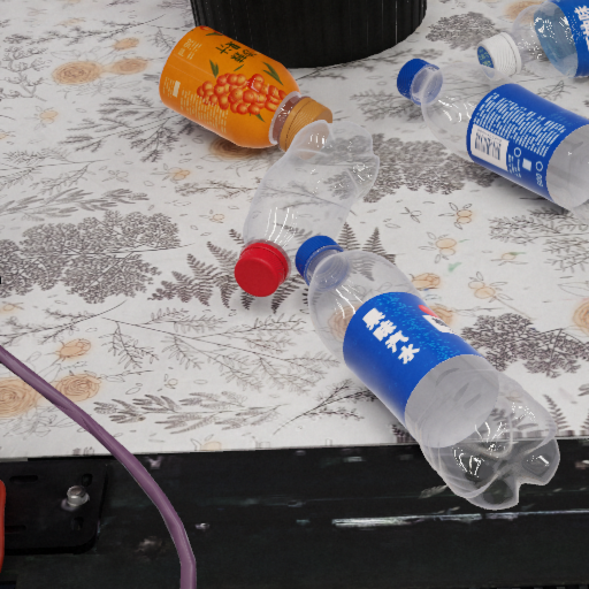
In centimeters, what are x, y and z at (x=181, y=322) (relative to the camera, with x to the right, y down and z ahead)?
(-7.0, 1.7, 110.9)

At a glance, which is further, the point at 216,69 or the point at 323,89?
the point at 323,89

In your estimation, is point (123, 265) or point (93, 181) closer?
point (123, 265)

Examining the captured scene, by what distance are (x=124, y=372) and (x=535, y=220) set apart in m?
0.292

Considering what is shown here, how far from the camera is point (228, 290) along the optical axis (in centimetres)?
113.3

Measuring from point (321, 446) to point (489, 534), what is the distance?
0.123 meters

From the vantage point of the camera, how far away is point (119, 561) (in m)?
0.927

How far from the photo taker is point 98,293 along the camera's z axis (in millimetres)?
1142

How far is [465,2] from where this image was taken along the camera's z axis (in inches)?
56.67

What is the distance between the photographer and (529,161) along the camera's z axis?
115.7cm

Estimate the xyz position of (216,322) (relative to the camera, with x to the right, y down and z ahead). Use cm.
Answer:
(-4.8, 1.7, 110.5)

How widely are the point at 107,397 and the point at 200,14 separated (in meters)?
0.440

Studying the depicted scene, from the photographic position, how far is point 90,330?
1109 mm

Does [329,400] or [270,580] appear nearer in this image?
[270,580]

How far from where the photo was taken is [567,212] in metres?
1.175

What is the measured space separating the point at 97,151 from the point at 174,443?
0.344 metres

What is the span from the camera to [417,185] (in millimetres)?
1217

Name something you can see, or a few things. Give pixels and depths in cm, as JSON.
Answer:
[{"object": "clear plastic bottle", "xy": [280, 216], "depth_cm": 110.4}]
